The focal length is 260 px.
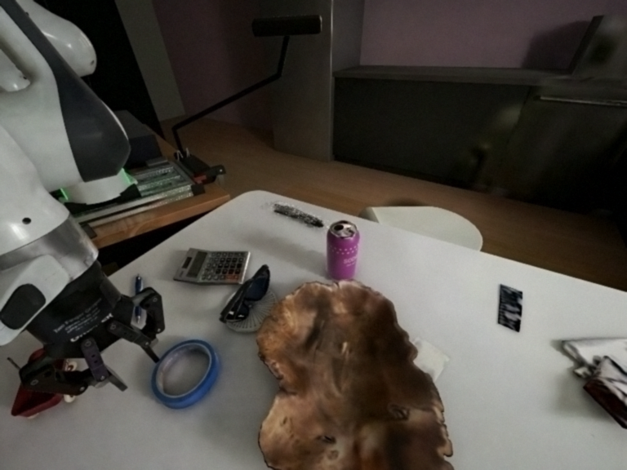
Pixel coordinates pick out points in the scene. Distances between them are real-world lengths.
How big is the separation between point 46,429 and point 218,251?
376 mm

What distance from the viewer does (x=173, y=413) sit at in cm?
37.2

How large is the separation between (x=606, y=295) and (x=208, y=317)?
790 mm

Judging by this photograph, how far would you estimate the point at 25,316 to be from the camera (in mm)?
195

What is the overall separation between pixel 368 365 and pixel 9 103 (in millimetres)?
511

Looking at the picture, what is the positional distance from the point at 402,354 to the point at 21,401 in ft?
1.77

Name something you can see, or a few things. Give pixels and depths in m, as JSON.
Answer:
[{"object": "brown wooden dish", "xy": [317, 357], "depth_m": 0.416}, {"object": "blue tape roll", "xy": [202, 390], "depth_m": 0.380}, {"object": "purple soda can", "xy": [341, 249], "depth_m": 0.498}, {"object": "silver calculator", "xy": [236, 263], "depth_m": 0.591}, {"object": "dark glasses", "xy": [248, 293], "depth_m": 0.523}, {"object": "black strip", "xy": [506, 317], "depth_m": 0.483}]

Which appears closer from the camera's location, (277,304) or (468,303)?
(277,304)

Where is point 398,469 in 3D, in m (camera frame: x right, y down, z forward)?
(0.093, 0.255, 0.282)

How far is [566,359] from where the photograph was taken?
0.42 meters

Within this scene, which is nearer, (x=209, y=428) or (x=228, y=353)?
(x=209, y=428)

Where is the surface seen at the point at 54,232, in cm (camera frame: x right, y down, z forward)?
(-21.8, -0.2, 21.8)

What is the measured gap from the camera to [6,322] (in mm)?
182

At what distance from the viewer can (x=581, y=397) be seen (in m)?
0.38

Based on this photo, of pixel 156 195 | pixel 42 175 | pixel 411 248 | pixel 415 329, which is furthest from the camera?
pixel 156 195

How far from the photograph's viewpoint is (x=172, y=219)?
765 millimetres

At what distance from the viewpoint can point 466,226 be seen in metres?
1.01

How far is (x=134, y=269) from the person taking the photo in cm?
60.1
